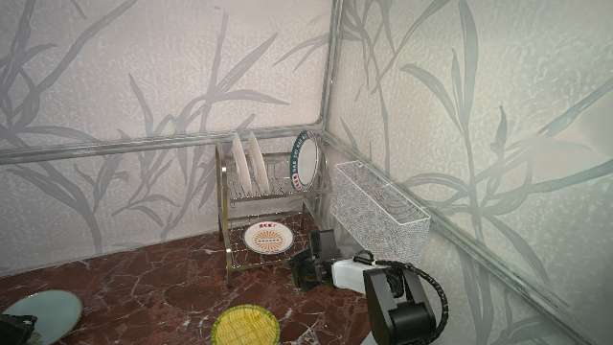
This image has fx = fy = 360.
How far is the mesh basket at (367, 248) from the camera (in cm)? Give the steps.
Physical span ≈ 19.4 cm
Edges: (357, 241), (396, 189)
Apparent span = √((396 - 357)² + (241 - 189)²) = 65 px
Depth = focal length · physical span / apparent span = 360 · 19.4 / 65 = 107.4 cm
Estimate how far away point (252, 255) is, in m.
1.262
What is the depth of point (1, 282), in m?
1.060
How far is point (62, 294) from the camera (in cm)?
102.0
